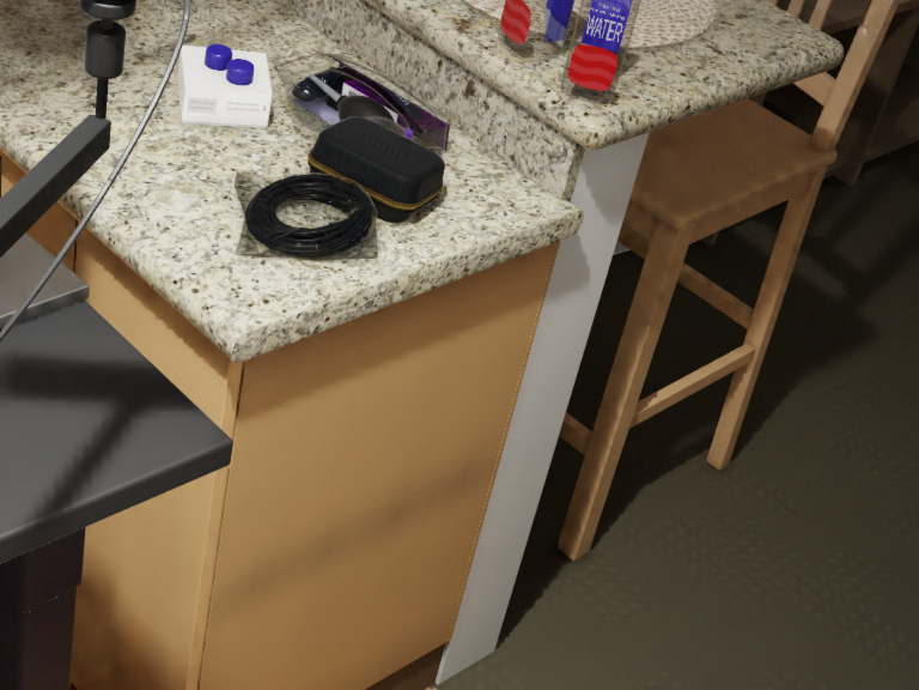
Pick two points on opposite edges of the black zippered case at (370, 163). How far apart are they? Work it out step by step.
Actual size ≈ 14.0 cm
Edge pixels: (319, 133), (431, 200)
Apparent size = √((431 − 319)² + (200 − 133)²) = 131 px
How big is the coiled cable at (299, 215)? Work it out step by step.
Actual size ≈ 13.7 cm
Edge pixels: (243, 213), (375, 219)
Apparent size = √((375 − 243)² + (219 − 213)²) = 132 px
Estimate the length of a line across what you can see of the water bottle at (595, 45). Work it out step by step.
Actual size ≈ 6.0 cm
Edge pixels: (571, 39), (625, 54)
Apparent size = √((625 − 571)² + (54 − 39)²) = 56 px
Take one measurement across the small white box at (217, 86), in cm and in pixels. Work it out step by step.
Actual size ≈ 11.0 cm
Edge pixels: (178, 84), (271, 89)
Apparent size = √((271 − 178)² + (89 − 84)²) = 93 px
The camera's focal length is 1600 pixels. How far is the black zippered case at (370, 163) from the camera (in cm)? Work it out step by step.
Distance from the camera = focal length × actual size ÷ apparent size = 1600 × 14.0 ÷ 131 = 171.0 cm
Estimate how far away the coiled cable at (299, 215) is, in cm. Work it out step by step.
Distance from the camera = focal length × actual size ÷ apparent size = 1600 × 13.7 ÷ 132 = 166.1 cm
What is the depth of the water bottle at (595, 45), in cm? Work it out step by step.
Distance from the camera = focal length × actual size ÷ apparent size = 1600 × 6.0 ÷ 56 = 171.4 cm
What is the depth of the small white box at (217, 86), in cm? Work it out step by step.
Distance from the camera = focal length × actual size ÷ apparent size = 1600 × 11.0 ÷ 93 = 189.2 cm
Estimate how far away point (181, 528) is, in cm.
174.2
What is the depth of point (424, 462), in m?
1.941
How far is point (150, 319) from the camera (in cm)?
165.3
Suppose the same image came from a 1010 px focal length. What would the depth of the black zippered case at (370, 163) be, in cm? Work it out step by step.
Distance from the camera = focal length × actual size ÷ apparent size = 1010 × 14.0 ÷ 131 = 107.9 cm
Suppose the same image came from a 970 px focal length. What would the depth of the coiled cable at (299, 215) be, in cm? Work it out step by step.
Distance from the camera = focal length × actual size ÷ apparent size = 970 × 13.7 ÷ 132 = 100.7 cm
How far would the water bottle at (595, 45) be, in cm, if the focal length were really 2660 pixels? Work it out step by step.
Distance from the camera = focal length × actual size ÷ apparent size = 2660 × 6.0 ÷ 56 = 285.0 cm
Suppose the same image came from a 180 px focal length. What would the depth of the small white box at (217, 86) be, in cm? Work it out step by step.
Distance from the camera = focal length × actual size ÷ apparent size = 180 × 11.0 ÷ 93 = 21.3 cm
